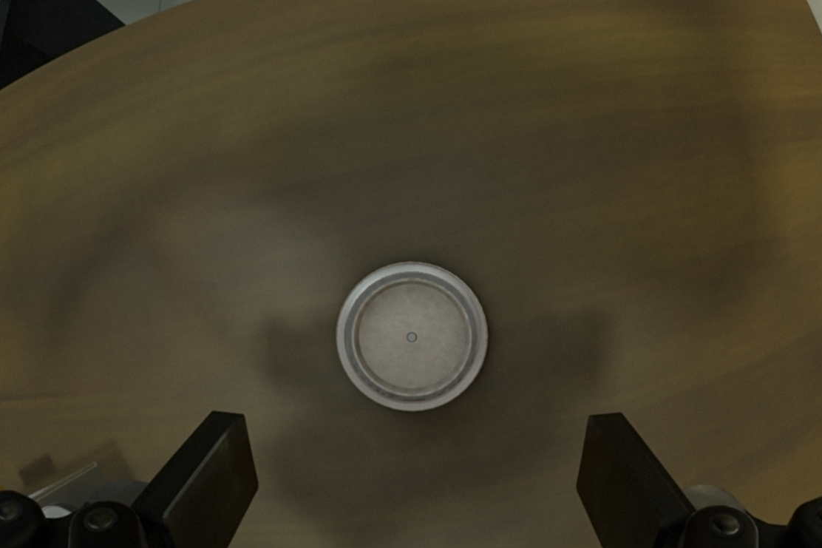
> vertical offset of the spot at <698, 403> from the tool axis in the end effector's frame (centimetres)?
It's 4.8 cm down in the gripper's frame.
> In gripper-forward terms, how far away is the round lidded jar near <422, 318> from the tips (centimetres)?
7.3 cm or so.
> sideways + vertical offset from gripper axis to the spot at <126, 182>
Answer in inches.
Move 6.0 in to the left and 2.5 in up.
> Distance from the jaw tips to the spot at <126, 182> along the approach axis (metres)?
It's 0.102 m.
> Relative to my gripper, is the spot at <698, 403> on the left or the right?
Looks like right.
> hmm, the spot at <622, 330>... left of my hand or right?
Easy: right.
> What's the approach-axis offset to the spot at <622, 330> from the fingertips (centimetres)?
Looks like 8.9 cm.
